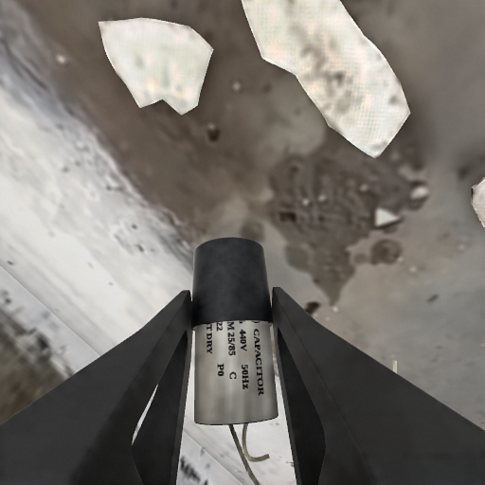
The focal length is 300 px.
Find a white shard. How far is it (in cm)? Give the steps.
Location: (179, 79)
Edges: (107, 56), (205, 73)
Apparent size = √((205 − 107)² + (73 − 56)²) = 99 px
Actual size ≈ 4.0 cm
Distance = focal length × actual size / apparent size = 300 × 4.0 / 99 = 12.1 cm
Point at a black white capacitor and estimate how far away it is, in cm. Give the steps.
Location: (241, 391)
Edges: (194, 403), (277, 403)
Apparent size = 277 − 194 = 83 px
Actual size ≈ 2.6 cm
Distance = focal length × actual size / apparent size = 300 × 2.6 / 83 = 9.4 cm
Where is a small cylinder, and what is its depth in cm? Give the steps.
Location: (231, 280)
Edges: (227, 237), (232, 321)
Apparent size = √((232 − 227)² + (321 − 237)²) = 84 px
Actual size ≈ 2.9 cm
Distance = focal length × actual size / apparent size = 300 × 2.9 / 84 = 10.4 cm
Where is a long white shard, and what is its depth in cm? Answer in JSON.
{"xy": [349, 83], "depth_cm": 10.7}
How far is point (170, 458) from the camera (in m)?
0.08
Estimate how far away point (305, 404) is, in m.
0.09
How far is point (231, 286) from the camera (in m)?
0.10
